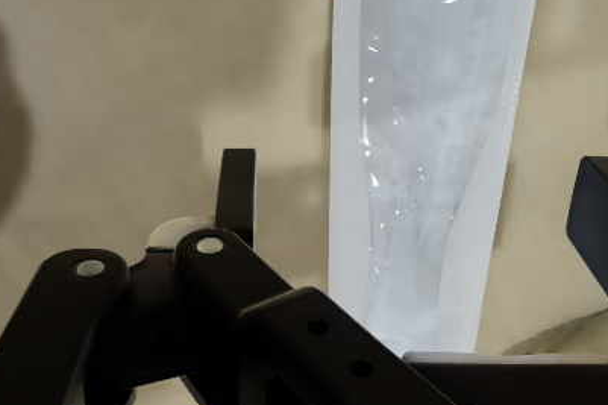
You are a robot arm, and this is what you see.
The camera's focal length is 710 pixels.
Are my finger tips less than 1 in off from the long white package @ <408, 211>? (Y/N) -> Y
